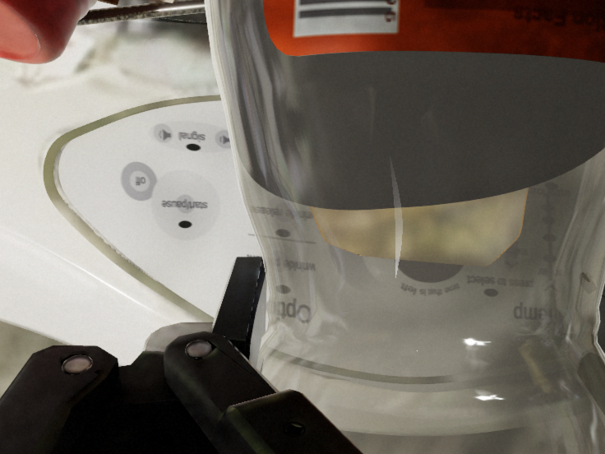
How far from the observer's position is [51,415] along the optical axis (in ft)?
0.33

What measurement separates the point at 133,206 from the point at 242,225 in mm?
50

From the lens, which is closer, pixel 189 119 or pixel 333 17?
pixel 333 17

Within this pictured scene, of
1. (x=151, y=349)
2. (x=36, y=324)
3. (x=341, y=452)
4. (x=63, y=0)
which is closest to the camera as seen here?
(x=341, y=452)

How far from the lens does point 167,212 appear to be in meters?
0.33

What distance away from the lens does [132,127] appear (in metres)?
0.34

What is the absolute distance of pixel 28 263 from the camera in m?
0.34

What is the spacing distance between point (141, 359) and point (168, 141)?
22.7 cm

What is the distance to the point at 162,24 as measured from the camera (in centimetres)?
35.2

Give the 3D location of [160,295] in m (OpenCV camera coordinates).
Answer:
(-0.063, 0.030, 0.327)

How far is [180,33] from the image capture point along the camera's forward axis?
352mm

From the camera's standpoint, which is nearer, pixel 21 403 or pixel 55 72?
pixel 21 403

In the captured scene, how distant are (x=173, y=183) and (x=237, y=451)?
0.25m

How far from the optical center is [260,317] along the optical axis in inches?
5.77

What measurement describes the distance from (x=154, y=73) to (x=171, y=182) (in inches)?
2.11

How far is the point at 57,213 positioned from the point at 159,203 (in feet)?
0.15

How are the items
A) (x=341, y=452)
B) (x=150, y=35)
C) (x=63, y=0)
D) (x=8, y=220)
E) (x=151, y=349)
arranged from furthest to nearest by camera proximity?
(x=150, y=35) > (x=8, y=220) > (x=63, y=0) > (x=151, y=349) > (x=341, y=452)

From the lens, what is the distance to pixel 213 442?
0.10 m

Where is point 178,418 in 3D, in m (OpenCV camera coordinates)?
(-0.019, 0.030, 0.115)

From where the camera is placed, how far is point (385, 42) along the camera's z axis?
0.434 feet

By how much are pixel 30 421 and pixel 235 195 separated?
0.800 ft

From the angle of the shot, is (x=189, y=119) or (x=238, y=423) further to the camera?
(x=189, y=119)

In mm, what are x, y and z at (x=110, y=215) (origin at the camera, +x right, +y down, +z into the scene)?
(-86, -5, 331)
